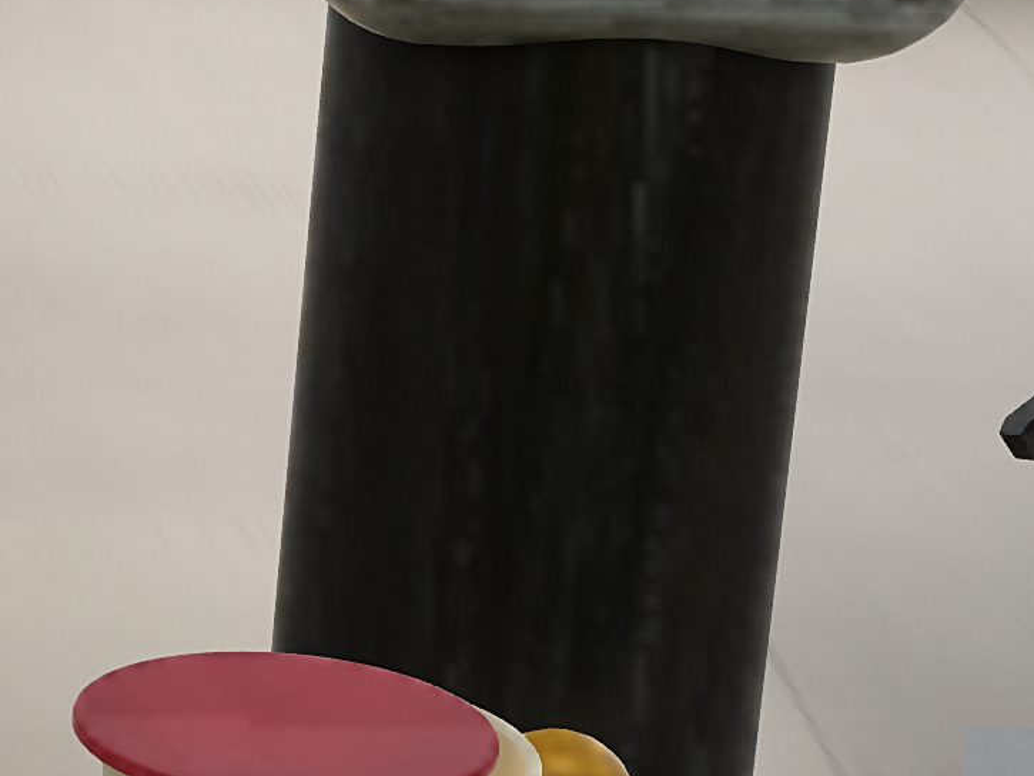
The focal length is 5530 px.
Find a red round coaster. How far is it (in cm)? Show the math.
Pixel: (344, 766)
Edge pixels: (71, 716), (498, 749)
Apparent size = sqrt((498 - 71)**2 + (749 - 716)**2) = 428 px
Real size ~ 8.9 cm
Distance = focal length * real size / apparent size = 5530 * 8.9 / 428 = 115.0 cm
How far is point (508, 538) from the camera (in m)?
1.379
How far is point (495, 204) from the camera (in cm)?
135.5
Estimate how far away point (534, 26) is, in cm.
133.2
